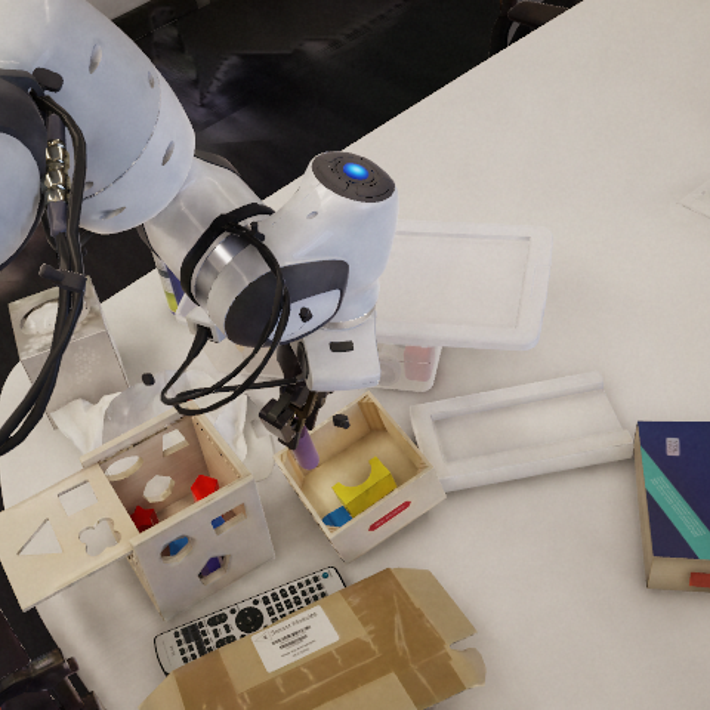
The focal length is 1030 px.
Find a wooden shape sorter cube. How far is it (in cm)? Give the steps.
Pixel: (182, 592)
Opposite edges: (17, 600), (247, 468)
Size in the image = √((247 - 17)² + (600 - 468)²) = 265 px
Physical size ≈ 25.7 cm
Depth = focal length × physical size / size in the image = 1030 × 25.7 / 265 = 99.9 cm
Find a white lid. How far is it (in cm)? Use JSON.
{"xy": [559, 407], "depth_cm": 117.8}
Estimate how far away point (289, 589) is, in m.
1.069
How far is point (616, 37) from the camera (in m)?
1.715
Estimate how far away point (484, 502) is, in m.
1.126
